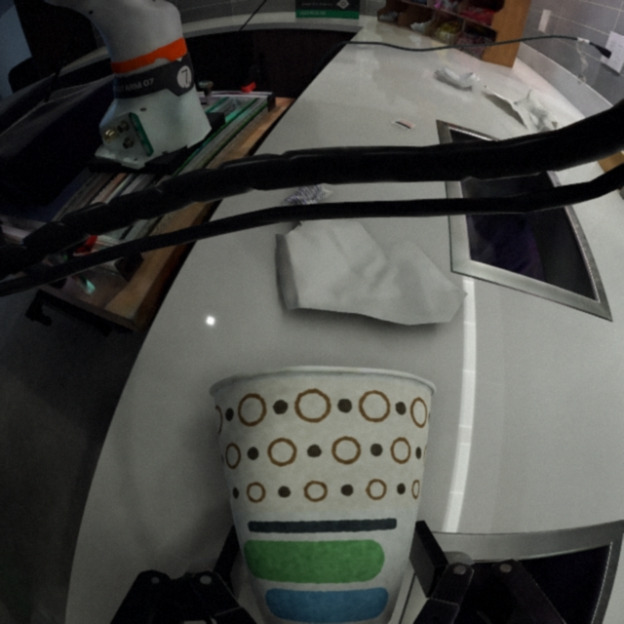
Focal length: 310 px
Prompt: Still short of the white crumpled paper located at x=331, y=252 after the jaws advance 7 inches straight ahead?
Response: No

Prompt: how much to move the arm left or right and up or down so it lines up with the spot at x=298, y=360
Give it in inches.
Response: 0.6 inches to the left / 3.4 inches up

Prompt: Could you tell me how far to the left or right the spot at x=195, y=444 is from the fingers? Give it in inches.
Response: 3.0 inches to the left

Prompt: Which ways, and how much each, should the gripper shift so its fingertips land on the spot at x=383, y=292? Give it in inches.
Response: 1.5 inches to the right / 5.1 inches up / 2.4 inches forward

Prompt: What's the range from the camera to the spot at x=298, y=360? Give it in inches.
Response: Approx. 7.3 inches

